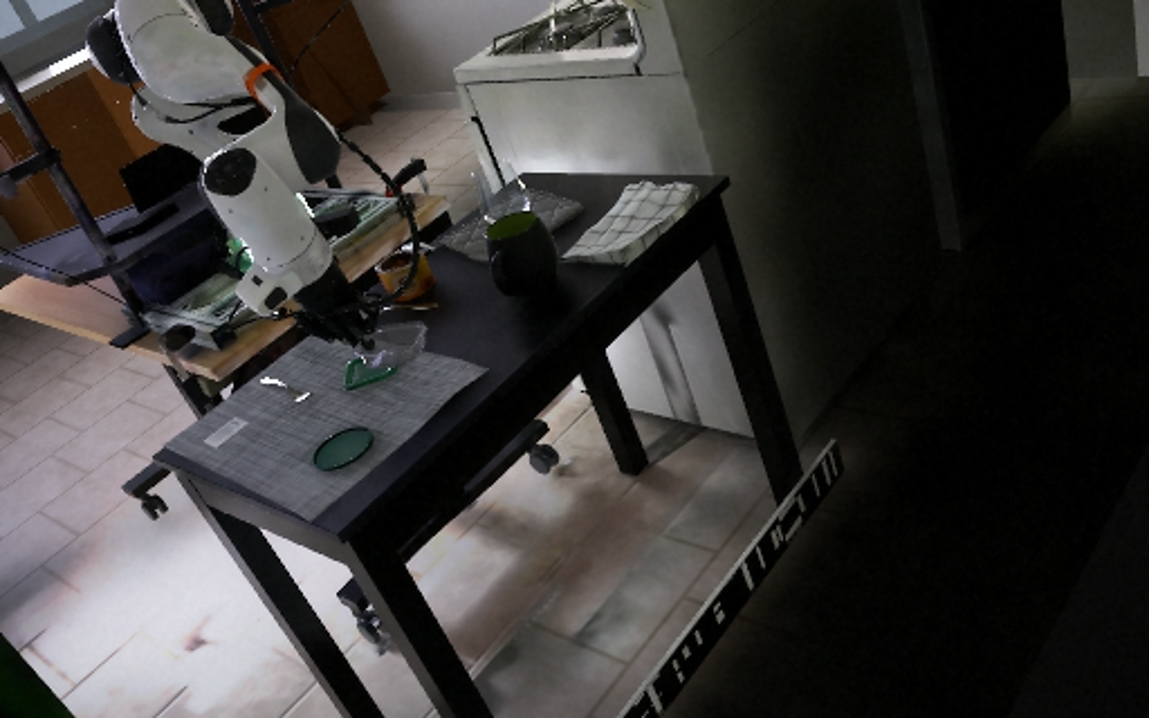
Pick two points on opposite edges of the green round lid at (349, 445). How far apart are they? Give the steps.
Real size ~ 8.8 cm
Edge pixels: (314, 463), (372, 434)
Size in the image = sqrt((372 - 314)**2 + (463 - 434)**2) = 65 px
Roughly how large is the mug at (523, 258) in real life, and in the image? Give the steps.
Real size ~ 13.6 cm
Edge pixels: (513, 213), (532, 293)
Size in the image = sqrt((532 - 513)**2 + (293 - 213)**2) = 82 px
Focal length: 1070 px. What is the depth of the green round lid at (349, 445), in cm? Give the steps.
Depth = focal length * real size / size in the image = 1070 * 8.8 / 65 = 144.9 cm
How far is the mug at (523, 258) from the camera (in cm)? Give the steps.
Depth = focal length * real size / size in the image = 1070 * 13.6 / 82 = 177.5 cm
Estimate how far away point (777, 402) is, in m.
2.027
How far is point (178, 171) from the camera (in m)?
2.351
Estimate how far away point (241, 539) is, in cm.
171.6
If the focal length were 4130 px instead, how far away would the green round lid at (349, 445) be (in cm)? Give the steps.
Depth = focal length * real size / size in the image = 4130 * 8.8 / 65 = 559.1 cm
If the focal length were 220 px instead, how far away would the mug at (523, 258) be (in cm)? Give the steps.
Depth = focal length * real size / size in the image = 220 * 13.6 / 82 = 36.5 cm
